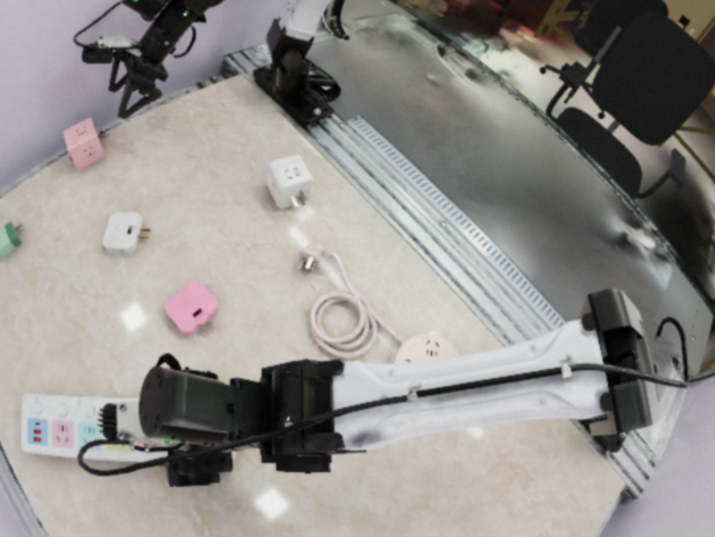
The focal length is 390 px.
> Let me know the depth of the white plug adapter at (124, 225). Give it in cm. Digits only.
52.2
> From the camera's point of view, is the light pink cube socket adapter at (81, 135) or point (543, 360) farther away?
light pink cube socket adapter at (81, 135)
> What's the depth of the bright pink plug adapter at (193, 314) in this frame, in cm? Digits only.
48.9
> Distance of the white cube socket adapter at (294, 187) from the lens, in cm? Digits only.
57.1
